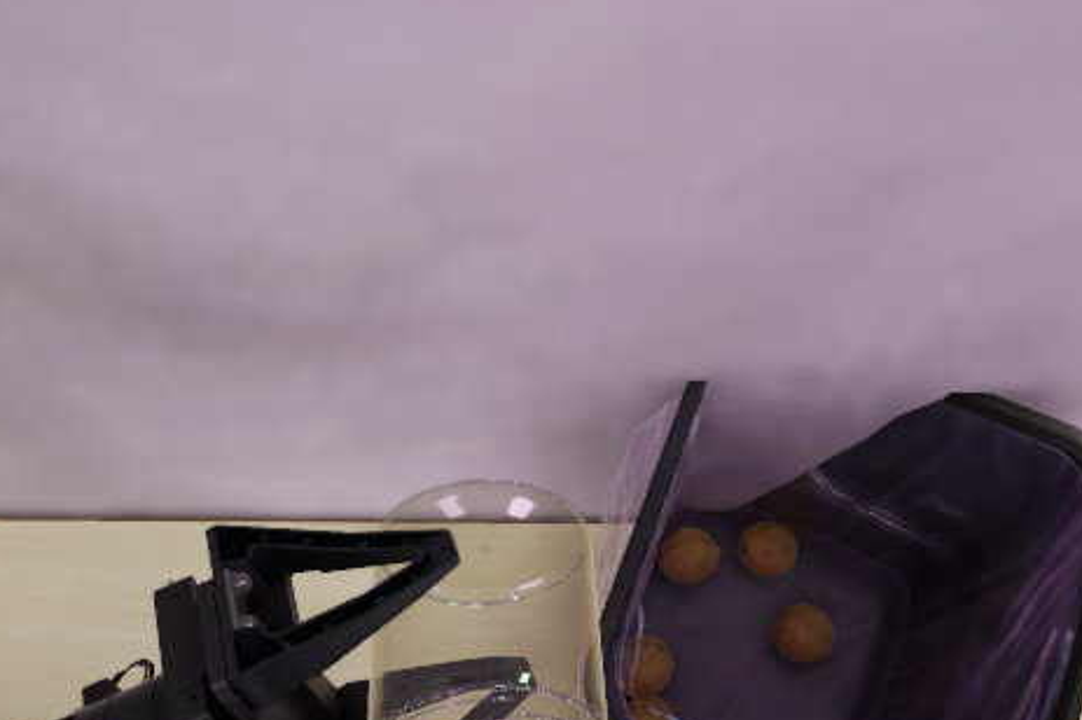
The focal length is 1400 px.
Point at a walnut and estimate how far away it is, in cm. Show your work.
Position in the image: (690, 566)
Edges: (668, 575), (709, 535)
Size in pixels = sqrt((709 - 668)**2 + (575 - 535)**2) = 57 px
Physical size ~ 3.5 cm
Distance from the camera = focal length * physical size / size in pixels = 1400 * 3.5 / 57 = 86.0 cm
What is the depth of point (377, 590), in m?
0.46
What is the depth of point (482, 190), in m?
0.43
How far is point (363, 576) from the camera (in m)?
0.86
